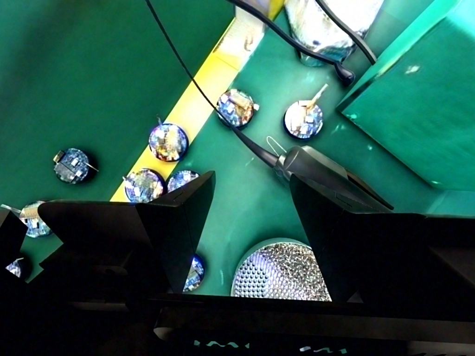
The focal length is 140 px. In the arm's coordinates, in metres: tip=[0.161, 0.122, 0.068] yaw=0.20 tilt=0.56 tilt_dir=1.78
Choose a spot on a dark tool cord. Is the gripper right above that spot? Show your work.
Dark tool cord: at (254, 147)
Spot straight below the gripper: (248, 179)
Gap right in the image: about 0.003 m
Gap up in the image: about 0.032 m
Image right, in the arm's axes = (cos(yaw), sin(yaw)) = (cos(0.20), sin(0.20)) = (0.980, 0.199)
Image up, in the arm's axes = (-sin(yaw), cos(yaw)) = (-0.199, 0.980)
Move = gap right * image right + gap up * image up = 0.003 * (0.980, 0.199) + 0.032 * (-0.199, 0.980) = (-0.003, 0.032) m
Goal = tip + move = (0.161, 0.122) + (-0.003, 0.032) = (0.158, 0.154) m
Length of the move = sqrt((-0.003)^2 + 0.032^2) = 0.032 m
Lined up (within 0.02 m)? 0.032 >= 0.02, so no
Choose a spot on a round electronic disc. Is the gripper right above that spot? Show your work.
Round electronic disc: at (310, 119)
Spot straight below the gripper: (248, 179)
Gap right in the image: about 0.070 m
Gap up in the image: about 0.072 m
Image right, in the arm's axes = (cos(yaw), sin(yaw)) = (cos(0.20), sin(0.20)) = (0.980, 0.199)
Image up, in the arm's axes = (-sin(yaw), cos(yaw)) = (-0.199, 0.980)
Move = gap right * image right + gap up * image up = 0.070 * (0.980, 0.199) + 0.072 * (-0.199, 0.980) = (0.054, 0.084) m
Goal = tip + move = (0.161, 0.122) + (0.054, 0.084) = (0.215, 0.206) m
Length of the move = sqrt(0.054^2 + 0.084^2) = 0.100 m
Lined up (within 0.02 m)? 0.100 >= 0.02, so no
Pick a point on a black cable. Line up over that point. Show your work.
Black cable: at (369, 53)
Spot straight below the gripper: (248, 179)
Gap right in the image: about 0.131 m
Gap up in the image: about 0.147 m
Image right, in the arm's axes = (cos(yaw), sin(yaw)) = (cos(0.20), sin(0.20)) = (0.980, 0.199)
Image up, in the arm's axes = (-sin(yaw), cos(yaw)) = (-0.199, 0.980)
Move = gap right * image right + gap up * image up = 0.131 * (0.980, 0.199) + 0.147 * (-0.199, 0.980) = (0.099, 0.170) m
Goal = tip + move = (0.161, 0.122) + (0.099, 0.170) = (0.260, 0.292) m
Length of the move = sqrt(0.099^2 + 0.170^2) = 0.197 m
Lined up already (within 0.02 m)? 0.197 >= 0.02, so no
